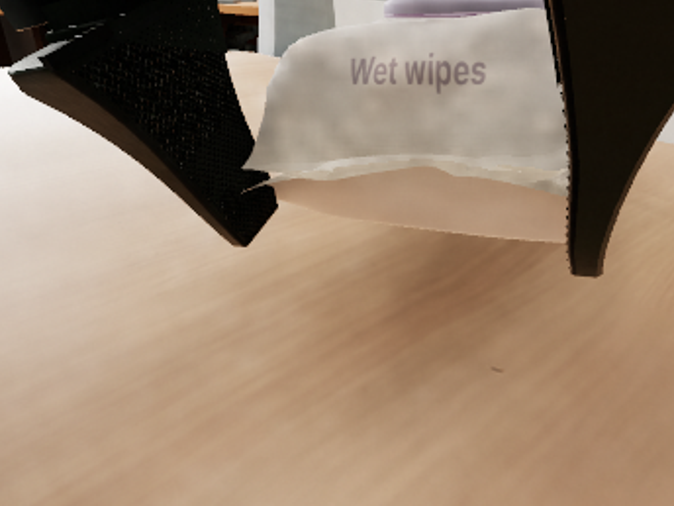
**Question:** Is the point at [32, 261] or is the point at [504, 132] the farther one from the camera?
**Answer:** The point at [32, 261] is further away.

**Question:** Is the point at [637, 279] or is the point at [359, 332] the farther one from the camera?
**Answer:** The point at [637, 279] is further away.

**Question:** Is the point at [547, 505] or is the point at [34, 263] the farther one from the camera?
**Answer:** The point at [34, 263] is further away.

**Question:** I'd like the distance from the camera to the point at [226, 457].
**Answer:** Roughly 0.130m from the viewpoint.

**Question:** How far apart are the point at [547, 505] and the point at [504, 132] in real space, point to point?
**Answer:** 0.090m

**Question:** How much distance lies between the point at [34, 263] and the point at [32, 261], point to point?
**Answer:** Straight line: 0.002m.

